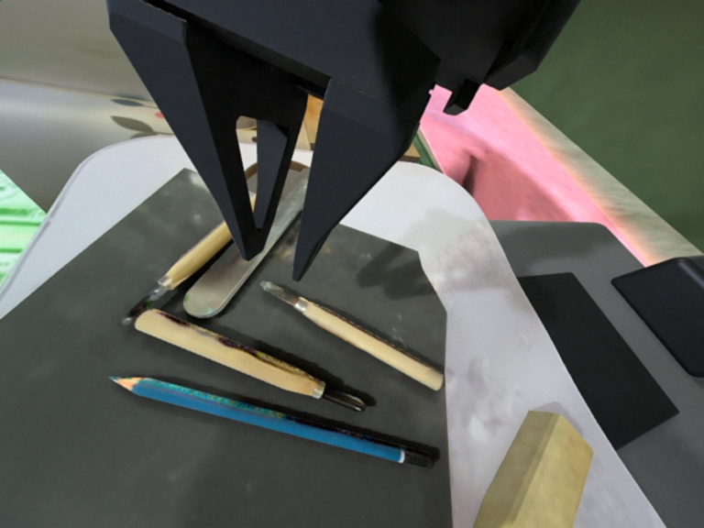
Determine whether pixel <647, 423> or the blue pencil at pixel <426, 462> is closer to the camera.

blue pencil at pixel <426, 462>

Of pixel <355, 276> and pixel <253, 330>, which has the smaller depth?

pixel <253, 330>

Work out how far the tan chisel at pixel <192, 265> is from the camera's viewpoint. (in cm)

13.5

Can you tell if the pale yellow wooden block at pixel <535, 484> is more than 26 centimetres away from the camera?

Nope.

